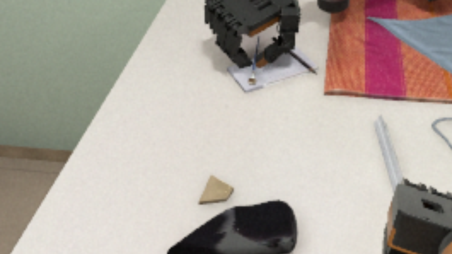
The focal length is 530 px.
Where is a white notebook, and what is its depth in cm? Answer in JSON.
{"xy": [294, 70], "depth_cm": 114.9}
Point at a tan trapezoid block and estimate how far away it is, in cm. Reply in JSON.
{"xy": [219, 193], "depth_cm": 87.2}
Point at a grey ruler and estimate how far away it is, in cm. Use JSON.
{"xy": [394, 171], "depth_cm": 89.5}
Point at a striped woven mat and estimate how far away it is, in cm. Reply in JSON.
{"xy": [405, 72], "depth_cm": 113.6}
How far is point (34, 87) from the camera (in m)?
2.165
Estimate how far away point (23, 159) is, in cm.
244.4
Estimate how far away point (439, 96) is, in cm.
106.4
